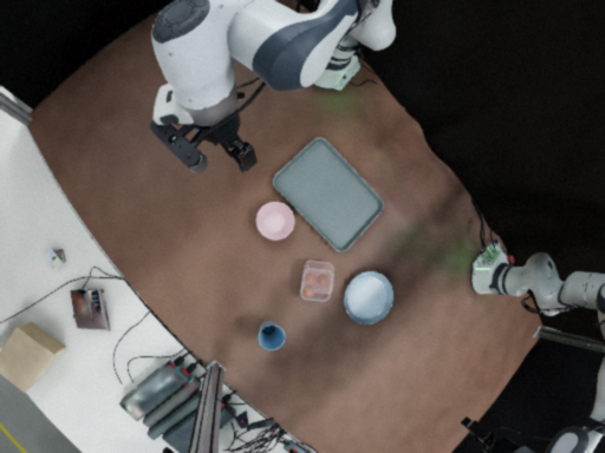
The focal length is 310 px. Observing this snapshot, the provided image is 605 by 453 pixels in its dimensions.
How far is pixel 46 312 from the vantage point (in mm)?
797

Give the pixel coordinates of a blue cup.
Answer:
(273, 342)

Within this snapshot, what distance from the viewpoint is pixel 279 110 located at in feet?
3.325

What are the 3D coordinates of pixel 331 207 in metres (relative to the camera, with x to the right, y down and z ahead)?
(0.098, -0.066, 1.028)

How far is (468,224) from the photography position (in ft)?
3.787

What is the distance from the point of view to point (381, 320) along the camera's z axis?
41.20 inches

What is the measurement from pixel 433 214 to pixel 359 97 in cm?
53.2

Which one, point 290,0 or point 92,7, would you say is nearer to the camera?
point 92,7

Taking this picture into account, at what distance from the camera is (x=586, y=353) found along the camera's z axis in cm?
91.9

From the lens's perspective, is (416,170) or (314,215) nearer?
(314,215)

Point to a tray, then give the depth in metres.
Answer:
(320, 197), 1.022 metres

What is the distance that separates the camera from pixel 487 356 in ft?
3.780

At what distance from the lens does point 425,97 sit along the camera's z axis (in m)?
0.982

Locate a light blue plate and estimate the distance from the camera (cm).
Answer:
[368,309], 102.7 cm

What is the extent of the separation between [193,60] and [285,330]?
87.0 centimetres

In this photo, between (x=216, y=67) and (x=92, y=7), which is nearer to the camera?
(x=216, y=67)

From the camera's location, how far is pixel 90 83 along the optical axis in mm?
871

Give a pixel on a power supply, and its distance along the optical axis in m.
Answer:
(188,392), 0.840 m

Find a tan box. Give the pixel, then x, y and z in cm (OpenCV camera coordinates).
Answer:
[18, 360], at (-100.5, 47.4, 67.1)

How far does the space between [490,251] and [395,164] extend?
1.746ft

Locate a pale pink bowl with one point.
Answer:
[273,217]

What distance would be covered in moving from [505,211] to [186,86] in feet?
3.937

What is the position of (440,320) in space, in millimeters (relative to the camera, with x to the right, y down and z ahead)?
(551, 376, 1100)
